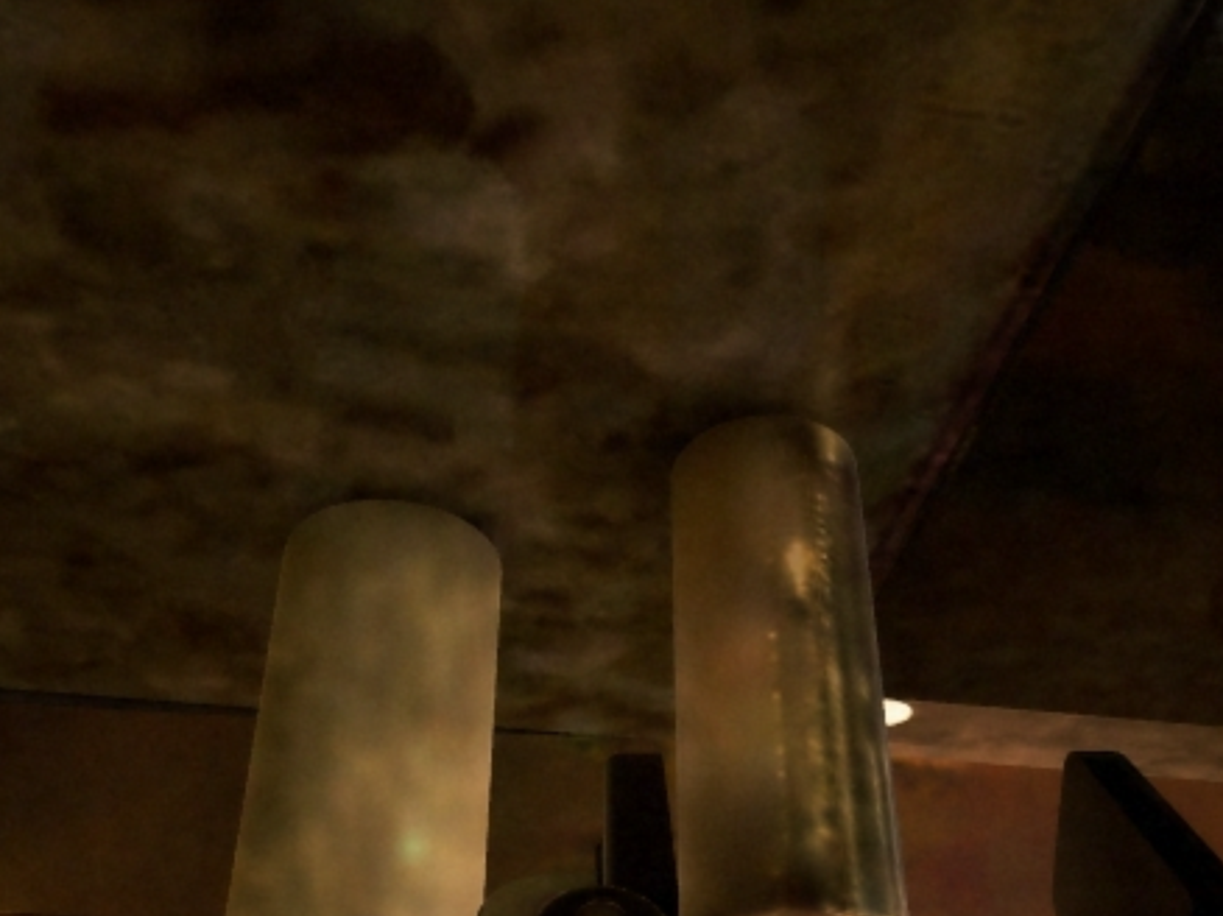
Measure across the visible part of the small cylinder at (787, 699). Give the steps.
True span ≈ 2.9 cm
Edges: (676, 702), (884, 698)
Apparent span = √((884 − 676)² + (702 − 698)²) = 208 px
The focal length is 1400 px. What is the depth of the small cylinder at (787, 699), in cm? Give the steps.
Depth = focal length × true span ÷ apparent span = 1400 × 2.9 ÷ 208 = 19.5 cm
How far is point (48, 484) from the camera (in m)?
0.232
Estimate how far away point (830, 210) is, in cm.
18.2
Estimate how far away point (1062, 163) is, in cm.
17.5
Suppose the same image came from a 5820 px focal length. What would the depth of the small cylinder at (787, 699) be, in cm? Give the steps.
Depth = focal length × true span ÷ apparent span = 5820 × 2.9 ÷ 208 = 81.1 cm
